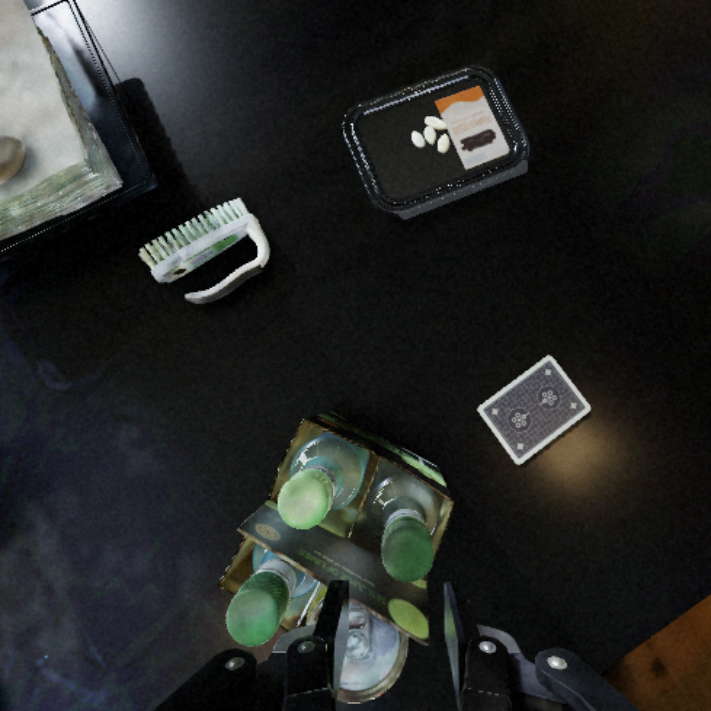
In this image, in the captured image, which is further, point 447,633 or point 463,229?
point 463,229

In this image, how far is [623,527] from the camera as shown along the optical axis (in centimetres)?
33.4

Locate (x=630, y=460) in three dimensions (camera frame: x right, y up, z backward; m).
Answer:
(0.254, -0.095, -0.338)

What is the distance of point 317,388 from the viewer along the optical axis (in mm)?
372

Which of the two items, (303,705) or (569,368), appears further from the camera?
(569,368)

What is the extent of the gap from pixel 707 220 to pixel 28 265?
67.6 centimetres

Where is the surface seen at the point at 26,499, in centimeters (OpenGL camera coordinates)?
(-28.7, -12.5, -38.8)

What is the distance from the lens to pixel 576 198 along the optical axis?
0.365m

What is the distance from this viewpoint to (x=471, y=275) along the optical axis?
0.368 metres

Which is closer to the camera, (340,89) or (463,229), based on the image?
(463,229)

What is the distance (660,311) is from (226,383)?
423 millimetres

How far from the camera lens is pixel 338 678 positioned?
0.445ft

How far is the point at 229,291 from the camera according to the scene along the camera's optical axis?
37.6 centimetres

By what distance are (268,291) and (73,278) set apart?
7.46 inches

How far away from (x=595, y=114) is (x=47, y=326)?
1.934 ft

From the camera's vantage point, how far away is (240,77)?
41.2 cm

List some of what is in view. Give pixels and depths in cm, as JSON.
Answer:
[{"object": "black tray", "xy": [128, 153], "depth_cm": 36.9}, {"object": "white scrubbing brush", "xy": [179, 259], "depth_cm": 35.6}, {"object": "plastic tray", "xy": [487, 121], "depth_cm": 37.7}, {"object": "single playing card", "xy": [524, 412], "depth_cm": 34.9}]

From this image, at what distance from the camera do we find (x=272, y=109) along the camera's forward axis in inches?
15.93
